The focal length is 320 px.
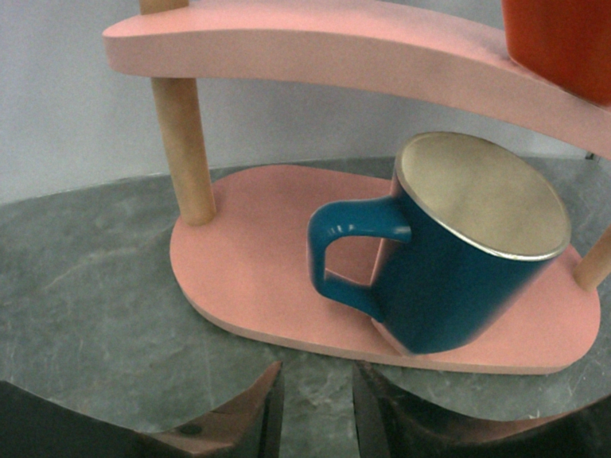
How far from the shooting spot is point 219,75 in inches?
3.16

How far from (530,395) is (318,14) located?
0.276 metres

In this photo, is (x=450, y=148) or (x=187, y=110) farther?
(x=187, y=110)

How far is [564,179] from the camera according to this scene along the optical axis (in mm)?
390

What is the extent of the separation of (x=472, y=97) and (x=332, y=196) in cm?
21.3

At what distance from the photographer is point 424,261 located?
113mm

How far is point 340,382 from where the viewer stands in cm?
19.4

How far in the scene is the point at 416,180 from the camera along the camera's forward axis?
159 millimetres

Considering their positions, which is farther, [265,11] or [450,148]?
[450,148]

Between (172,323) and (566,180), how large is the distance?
57.5 cm

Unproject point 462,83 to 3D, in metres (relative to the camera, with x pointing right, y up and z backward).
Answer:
(0.040, 0.037, -0.068)

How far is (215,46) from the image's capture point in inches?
2.91

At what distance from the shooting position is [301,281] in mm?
216

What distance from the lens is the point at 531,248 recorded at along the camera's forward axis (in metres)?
0.127

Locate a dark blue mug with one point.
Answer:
(451, 192)

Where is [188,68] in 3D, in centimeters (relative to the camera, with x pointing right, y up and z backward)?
(-3.4, 4.7, -8.0)

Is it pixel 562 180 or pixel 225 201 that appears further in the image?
pixel 562 180

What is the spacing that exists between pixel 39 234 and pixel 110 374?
211 mm
